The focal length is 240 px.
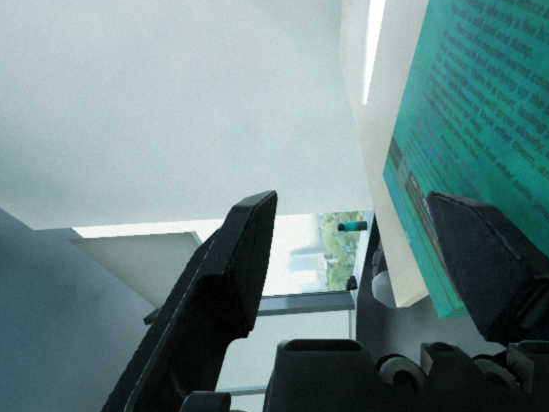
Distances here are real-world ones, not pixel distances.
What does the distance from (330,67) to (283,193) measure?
36.11 inches

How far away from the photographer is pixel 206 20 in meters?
0.927

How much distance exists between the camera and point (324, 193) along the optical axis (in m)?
1.714

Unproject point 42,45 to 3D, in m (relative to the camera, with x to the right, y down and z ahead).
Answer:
(-0.855, -0.621, 1.086)

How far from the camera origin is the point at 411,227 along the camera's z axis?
0.686 ft

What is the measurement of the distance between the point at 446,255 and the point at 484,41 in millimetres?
115

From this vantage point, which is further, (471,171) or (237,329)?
(471,171)

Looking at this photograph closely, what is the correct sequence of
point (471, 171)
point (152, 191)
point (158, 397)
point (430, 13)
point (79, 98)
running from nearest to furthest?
point (158, 397) → point (471, 171) → point (430, 13) → point (79, 98) → point (152, 191)

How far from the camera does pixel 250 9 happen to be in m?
0.876

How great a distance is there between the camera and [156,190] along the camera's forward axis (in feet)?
5.944

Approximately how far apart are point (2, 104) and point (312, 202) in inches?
64.60

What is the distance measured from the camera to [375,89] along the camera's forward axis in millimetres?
391

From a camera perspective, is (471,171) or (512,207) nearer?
(512,207)

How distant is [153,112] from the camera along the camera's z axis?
51.09 inches

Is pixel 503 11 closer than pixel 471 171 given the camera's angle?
Yes

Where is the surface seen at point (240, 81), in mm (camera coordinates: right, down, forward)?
(-132, -565, 1110)

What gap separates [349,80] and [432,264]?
1.957 ft

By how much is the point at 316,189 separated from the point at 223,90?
2.837 ft

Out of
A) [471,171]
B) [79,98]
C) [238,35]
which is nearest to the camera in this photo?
[471,171]

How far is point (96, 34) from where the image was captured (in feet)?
3.359

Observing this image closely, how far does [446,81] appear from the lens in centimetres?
13.4

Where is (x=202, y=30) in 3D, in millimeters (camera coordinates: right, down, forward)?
(-254, -672, 958)

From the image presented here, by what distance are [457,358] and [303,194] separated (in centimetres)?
173.4
